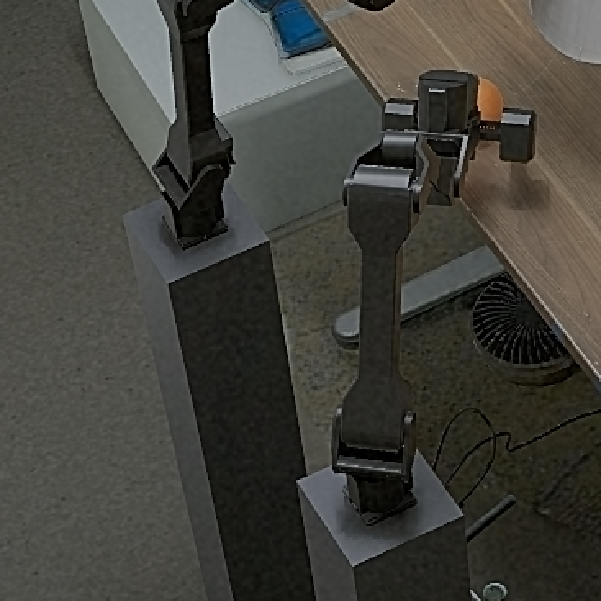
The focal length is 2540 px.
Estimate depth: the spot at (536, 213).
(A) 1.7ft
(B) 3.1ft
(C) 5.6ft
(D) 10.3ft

D

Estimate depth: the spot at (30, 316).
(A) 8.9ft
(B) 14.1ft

B

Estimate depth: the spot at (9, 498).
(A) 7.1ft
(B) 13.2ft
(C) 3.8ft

B

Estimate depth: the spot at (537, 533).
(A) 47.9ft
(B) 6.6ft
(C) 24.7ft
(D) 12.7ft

D

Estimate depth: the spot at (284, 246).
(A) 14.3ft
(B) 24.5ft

A

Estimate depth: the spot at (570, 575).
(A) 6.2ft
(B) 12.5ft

B

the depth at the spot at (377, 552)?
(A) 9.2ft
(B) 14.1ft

A

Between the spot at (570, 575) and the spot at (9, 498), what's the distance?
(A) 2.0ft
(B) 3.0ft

B

